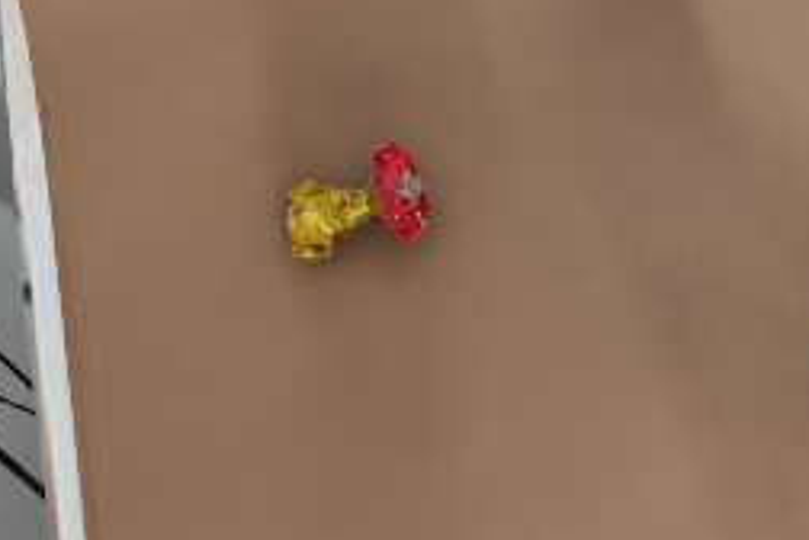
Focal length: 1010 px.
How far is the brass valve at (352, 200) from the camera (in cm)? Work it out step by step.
Actual size ≈ 7.6 cm
Edge pixels: (289, 214), (423, 185)
Apparent size = √((423 - 289)² + (214 - 185)²) = 137 px
Distance = focal length · actual size / apparent size = 1010 · 7.6 / 137 = 56.0 cm
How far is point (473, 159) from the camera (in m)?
0.570
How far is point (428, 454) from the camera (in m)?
0.530
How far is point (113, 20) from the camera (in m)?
0.642
